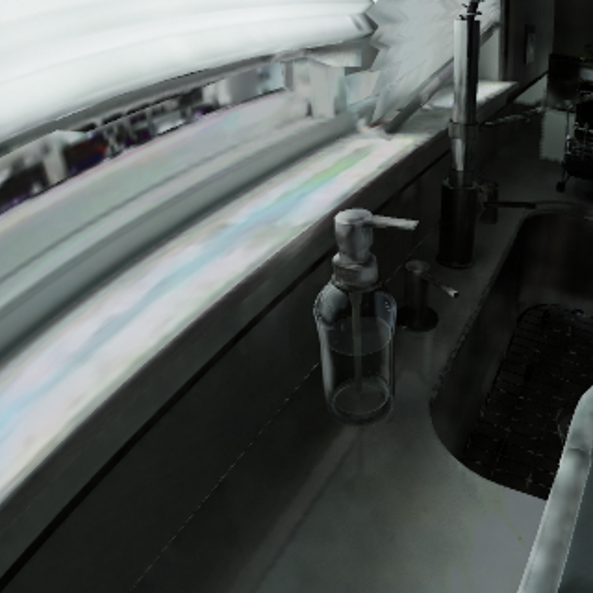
For this image, determine the depth of the dish rack at pixel column 577, row 164. (Unit: millimetres)
906 mm

need distance the dish rack at pixel column 577, row 164 to the clear soap dispenser at pixel column 365, row 380
(Unit: millimetres)
789 mm

Tell me the distance from the viewpoint to the clear soap dispenser at pixel column 365, row 380. (Unit: millimetres)
415 mm

